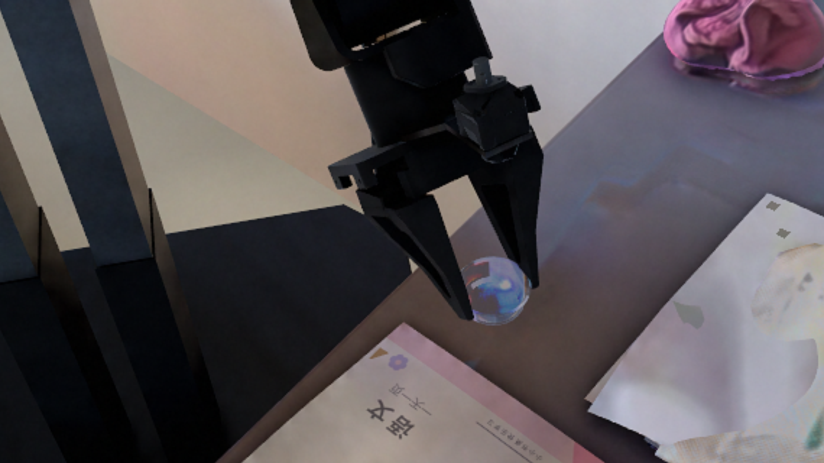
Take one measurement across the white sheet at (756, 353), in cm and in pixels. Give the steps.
Actual size ≈ 9.9 cm
Edges: (679, 288), (804, 393)
Size in the image = √((804 − 679)² + (393 − 288)²) = 163 px
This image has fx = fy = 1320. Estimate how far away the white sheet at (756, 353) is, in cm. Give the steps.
Distance from the camera = focal length × actual size ÷ size in the image = 1320 × 9.9 ÷ 163 = 80.2 cm
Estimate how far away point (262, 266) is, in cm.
152.2
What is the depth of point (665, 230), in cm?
86.3
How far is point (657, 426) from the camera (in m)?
0.75
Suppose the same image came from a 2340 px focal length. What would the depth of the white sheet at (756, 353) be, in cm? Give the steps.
Distance from the camera = focal length × actual size ÷ size in the image = 2340 × 9.9 ÷ 163 = 142.1 cm
